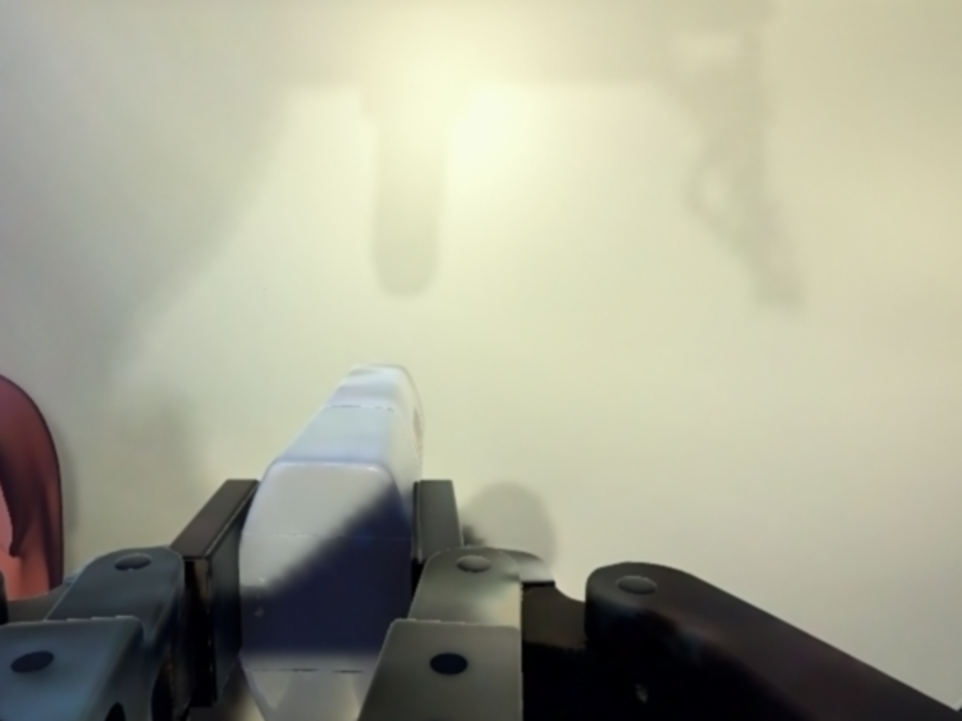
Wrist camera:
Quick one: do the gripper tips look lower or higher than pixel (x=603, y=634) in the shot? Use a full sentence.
In the shot, the gripper tips appear higher than pixel (x=603, y=634).

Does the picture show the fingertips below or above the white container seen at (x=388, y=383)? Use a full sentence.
The fingertips appear below the white container seen at (x=388, y=383) in the picture.

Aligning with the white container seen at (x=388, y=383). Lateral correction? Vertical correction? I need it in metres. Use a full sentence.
Lining up the fingers on the white container seen at (x=388, y=383) means moving them 0.006 metres to the right and 0.019 metres up.

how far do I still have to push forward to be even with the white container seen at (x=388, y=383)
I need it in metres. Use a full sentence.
Along the tool axis, the white container seen at (x=388, y=383) sits beyond the tool tip by 0.053 metres.

